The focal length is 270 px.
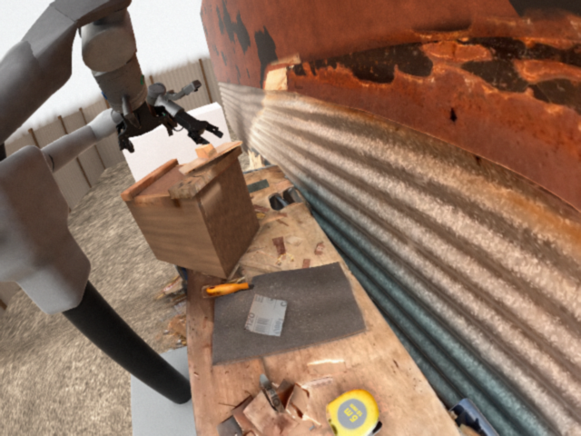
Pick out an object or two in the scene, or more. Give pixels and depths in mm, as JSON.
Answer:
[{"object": "large dark sandpaper sheet", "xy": [322, 296], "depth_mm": 506}, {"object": "wooden box", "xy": [208, 225], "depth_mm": 528}, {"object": "light wooden board", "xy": [208, 151], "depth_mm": 537}, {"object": "yellow tape measure", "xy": [349, 418], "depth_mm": 277}]

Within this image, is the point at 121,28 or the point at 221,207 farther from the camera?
the point at 221,207

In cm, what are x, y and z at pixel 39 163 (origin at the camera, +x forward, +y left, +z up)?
(41.9, 58.4, 12.6)

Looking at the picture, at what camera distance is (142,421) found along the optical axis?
2.607 ft

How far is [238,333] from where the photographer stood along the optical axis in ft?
1.51

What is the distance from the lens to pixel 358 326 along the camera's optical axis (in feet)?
1.41

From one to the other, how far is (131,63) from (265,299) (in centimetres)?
45.5

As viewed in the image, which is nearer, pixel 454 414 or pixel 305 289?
pixel 454 414

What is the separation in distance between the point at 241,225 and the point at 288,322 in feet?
0.90

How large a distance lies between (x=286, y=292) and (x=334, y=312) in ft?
0.34

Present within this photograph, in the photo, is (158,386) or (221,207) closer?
(221,207)

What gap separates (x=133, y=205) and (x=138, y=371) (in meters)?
0.56

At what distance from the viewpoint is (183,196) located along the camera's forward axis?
478mm

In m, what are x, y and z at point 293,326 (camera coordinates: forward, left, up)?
(0.457, -0.006, -0.196)

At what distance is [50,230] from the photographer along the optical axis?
0.42 m

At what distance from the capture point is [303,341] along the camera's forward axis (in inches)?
16.77

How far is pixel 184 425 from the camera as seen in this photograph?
788mm

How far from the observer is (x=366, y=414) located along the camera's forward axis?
0.903 feet
